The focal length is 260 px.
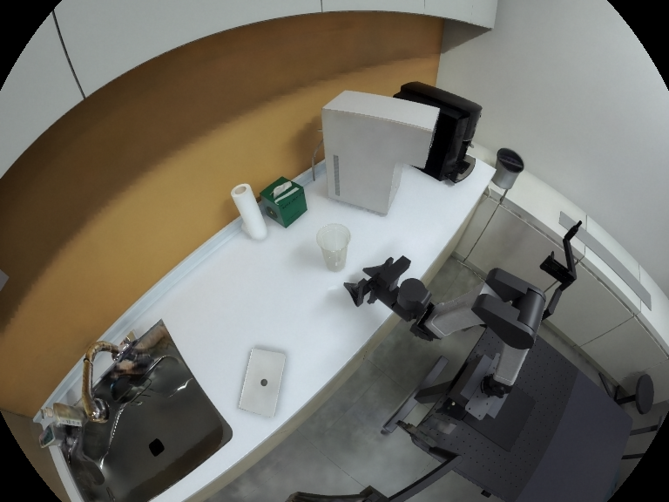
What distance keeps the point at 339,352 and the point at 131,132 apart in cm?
78.8

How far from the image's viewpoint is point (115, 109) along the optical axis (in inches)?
14.59

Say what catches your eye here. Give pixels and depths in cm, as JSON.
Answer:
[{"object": "white paper towel roll", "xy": [250, 226], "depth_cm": 81.1}, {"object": "sink faucet", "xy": [94, 407], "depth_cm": 32.6}, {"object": "green tissue box", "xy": [297, 204], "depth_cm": 88.2}, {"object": "clear plastic cup", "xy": [337, 251], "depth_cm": 68.2}, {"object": "water dispenser", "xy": [359, 174], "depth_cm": 81.1}, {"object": "silver knock box", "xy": [504, 171], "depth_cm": 111.1}]

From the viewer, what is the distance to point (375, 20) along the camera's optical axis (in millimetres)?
736

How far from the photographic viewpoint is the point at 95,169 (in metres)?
0.41

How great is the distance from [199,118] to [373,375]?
1.48 m

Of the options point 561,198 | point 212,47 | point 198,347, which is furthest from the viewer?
point 561,198

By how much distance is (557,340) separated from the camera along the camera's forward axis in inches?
52.36

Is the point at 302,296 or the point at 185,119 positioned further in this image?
the point at 302,296

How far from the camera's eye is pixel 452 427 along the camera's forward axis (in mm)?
573

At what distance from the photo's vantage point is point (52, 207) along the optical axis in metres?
0.34

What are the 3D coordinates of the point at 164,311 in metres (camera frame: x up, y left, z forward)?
(-0.207, 0.583, 0.723)

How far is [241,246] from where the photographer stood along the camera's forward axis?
86.7cm

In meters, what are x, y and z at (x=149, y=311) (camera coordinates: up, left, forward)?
(-0.214, 0.655, 0.722)

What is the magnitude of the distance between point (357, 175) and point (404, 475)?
153.8 centimetres

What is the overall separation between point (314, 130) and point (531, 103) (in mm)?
1299

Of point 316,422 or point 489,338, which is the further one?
point 316,422

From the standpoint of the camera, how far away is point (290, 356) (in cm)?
64.5
